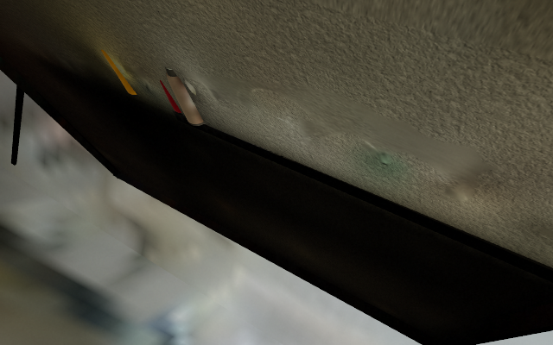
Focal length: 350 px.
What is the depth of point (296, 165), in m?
0.59
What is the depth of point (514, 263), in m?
0.48
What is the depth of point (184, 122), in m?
0.69
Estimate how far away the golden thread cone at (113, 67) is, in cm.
66.9
